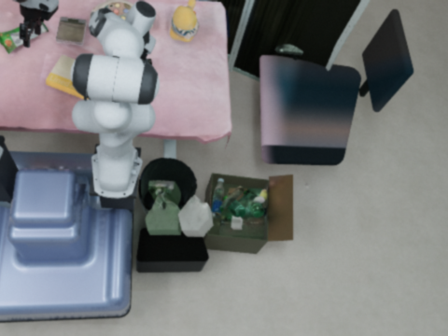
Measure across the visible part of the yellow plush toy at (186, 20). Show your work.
Physical span ≈ 11.6 cm
Edges: (171, 18), (198, 22)
Span in pixels = √((198 − 171)² + (22 − 18)²) = 27 px
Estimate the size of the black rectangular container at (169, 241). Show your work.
Physical span ≈ 30.5 cm
Edges: (140, 233), (205, 234)
Span in pixels = √((205 − 140)² + (234 − 233)²) = 65 px
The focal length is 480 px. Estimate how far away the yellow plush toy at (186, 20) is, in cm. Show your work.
Depth = focal length × physical span / span in pixels = 480 × 11.6 / 27 = 206.2 cm
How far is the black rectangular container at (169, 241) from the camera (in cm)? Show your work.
Depth = focal length × physical span / span in pixels = 480 × 30.5 / 65 = 225.2 cm
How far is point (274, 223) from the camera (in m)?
2.398
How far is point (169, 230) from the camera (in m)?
2.247
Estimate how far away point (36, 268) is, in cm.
197.9
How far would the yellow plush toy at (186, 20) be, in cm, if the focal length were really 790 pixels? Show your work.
Depth = focal length × physical span / span in pixels = 790 × 11.6 / 27 = 339.4 cm
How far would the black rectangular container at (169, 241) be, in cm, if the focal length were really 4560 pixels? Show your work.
Depth = focal length × physical span / span in pixels = 4560 × 30.5 / 65 = 2139.7 cm
